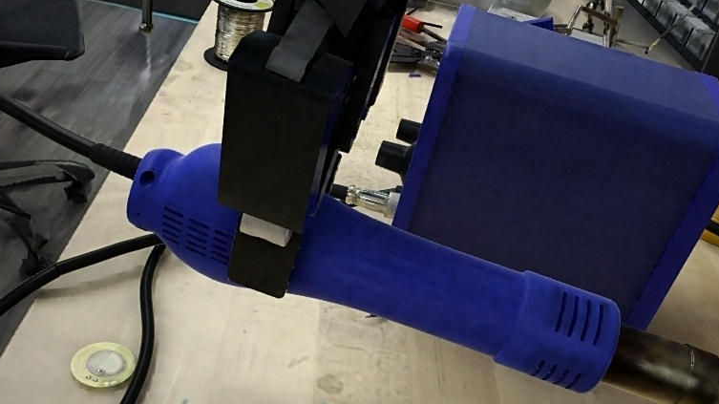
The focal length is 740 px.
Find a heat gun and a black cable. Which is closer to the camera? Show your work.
Heat gun: pixel (354, 257), depth ≈ 26.1 cm
Black cable: pixel (23, 293), depth ≈ 34.7 cm
Compare the depths: 26.1 < 34.7
Answer: heat gun
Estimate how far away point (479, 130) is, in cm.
36.1
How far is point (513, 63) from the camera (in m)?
0.350
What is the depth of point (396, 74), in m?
0.695
